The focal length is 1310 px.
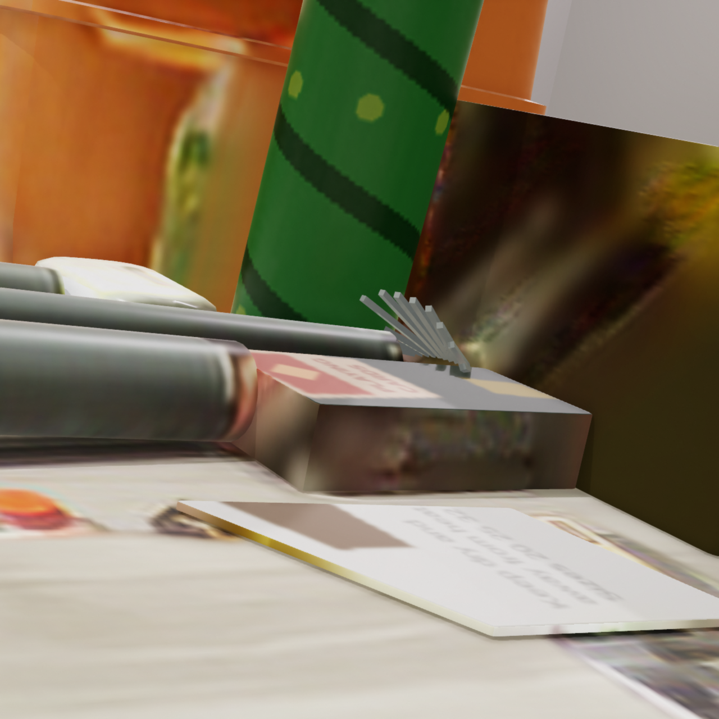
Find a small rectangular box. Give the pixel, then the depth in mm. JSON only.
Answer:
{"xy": [349, 402], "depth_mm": 321}

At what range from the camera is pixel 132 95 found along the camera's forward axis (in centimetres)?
44.6

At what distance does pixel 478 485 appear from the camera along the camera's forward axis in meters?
0.35

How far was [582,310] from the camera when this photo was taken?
37.1cm

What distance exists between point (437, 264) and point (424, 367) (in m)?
0.05

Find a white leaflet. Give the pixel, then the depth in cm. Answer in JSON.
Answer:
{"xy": [400, 553], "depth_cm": 28.0}

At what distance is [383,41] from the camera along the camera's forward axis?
37.8cm

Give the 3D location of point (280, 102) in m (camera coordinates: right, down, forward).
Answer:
(-0.025, -0.080, 0.406)

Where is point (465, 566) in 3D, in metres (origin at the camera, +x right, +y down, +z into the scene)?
(0.023, 0.044, 0.280)

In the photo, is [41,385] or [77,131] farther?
[77,131]

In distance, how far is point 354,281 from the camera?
40.0cm

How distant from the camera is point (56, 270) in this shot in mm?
393

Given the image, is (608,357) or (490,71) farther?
(490,71)

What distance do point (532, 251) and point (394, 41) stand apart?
0.07m

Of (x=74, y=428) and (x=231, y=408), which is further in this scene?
(x=231, y=408)

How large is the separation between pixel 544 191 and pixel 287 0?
5.48 inches

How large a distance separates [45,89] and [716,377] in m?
0.24

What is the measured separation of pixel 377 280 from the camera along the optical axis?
40.4 cm

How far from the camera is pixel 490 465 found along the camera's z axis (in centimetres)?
34.9
